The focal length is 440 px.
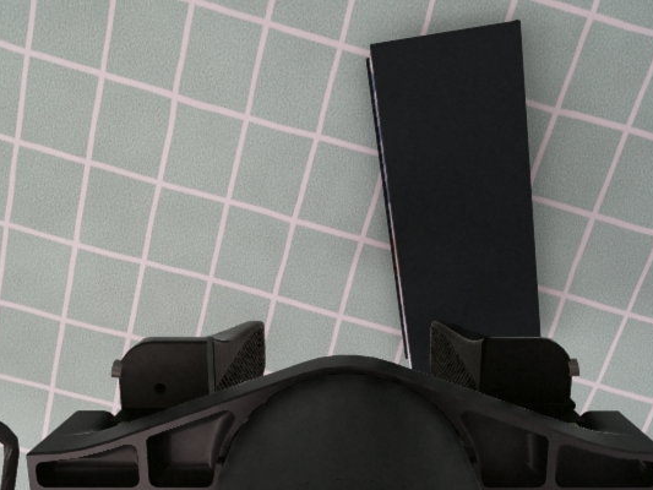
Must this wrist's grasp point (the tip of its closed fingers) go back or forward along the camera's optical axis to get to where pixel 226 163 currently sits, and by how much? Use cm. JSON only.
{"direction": "forward", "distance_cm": 5.2}

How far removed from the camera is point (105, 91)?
240 mm

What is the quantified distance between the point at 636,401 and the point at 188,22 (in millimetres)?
331

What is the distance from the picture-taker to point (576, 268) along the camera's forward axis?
243mm

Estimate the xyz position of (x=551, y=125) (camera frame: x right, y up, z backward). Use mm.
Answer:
(119, 63, -229)

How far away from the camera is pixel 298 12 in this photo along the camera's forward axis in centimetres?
22.6

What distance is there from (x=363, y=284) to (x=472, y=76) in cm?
12.2

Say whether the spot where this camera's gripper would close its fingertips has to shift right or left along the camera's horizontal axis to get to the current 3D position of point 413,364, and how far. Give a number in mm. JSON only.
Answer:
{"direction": "right", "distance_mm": 35}

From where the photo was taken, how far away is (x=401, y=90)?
0.197 metres

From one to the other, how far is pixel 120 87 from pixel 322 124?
0.354 feet

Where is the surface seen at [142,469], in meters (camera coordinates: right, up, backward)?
(-0.041, -0.051, -0.102)

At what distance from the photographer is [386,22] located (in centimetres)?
22.4

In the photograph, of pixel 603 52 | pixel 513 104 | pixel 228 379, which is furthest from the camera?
pixel 603 52

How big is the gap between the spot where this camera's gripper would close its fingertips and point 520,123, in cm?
12.6

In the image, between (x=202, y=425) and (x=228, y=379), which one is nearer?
(x=202, y=425)

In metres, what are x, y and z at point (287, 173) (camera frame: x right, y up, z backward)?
(-0.021, 0.039, -0.242)

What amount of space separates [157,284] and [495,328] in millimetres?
187

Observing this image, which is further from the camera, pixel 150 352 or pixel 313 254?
pixel 313 254

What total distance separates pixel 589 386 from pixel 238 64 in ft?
0.890

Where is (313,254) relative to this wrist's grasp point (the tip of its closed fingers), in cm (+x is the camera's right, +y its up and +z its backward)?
(-1.7, 3.9, -5.9)

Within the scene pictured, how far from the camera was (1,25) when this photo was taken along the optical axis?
0.236 metres

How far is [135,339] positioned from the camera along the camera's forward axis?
26.8 centimetres

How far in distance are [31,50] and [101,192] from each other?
0.079 meters

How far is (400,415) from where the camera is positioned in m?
0.083

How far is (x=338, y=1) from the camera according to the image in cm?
22.3

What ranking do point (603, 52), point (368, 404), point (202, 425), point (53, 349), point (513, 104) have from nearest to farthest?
point (368, 404) → point (202, 425) → point (513, 104) → point (603, 52) → point (53, 349)

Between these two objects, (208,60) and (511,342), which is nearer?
(511,342)
